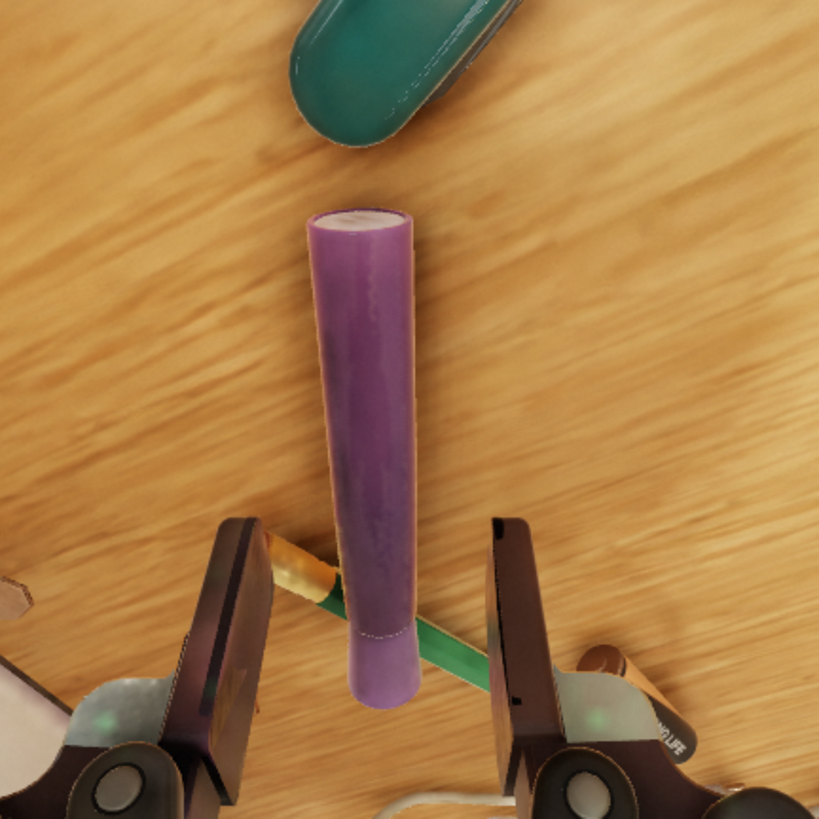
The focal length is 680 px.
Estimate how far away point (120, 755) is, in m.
0.081
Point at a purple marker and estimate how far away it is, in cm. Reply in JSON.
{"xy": [376, 444], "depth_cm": 12.9}
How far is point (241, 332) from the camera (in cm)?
14.0
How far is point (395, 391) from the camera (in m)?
0.126
